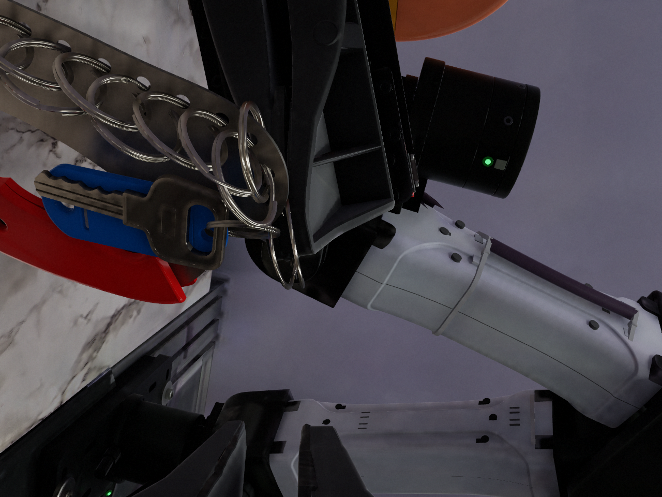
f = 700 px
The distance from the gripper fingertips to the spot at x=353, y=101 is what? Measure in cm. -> 14.1 centimetres
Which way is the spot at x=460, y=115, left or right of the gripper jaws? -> right
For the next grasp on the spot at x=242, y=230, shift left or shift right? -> left
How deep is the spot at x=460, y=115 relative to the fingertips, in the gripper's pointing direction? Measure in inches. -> 8.0 inches
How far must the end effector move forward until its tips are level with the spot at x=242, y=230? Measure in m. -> 0.057 metres
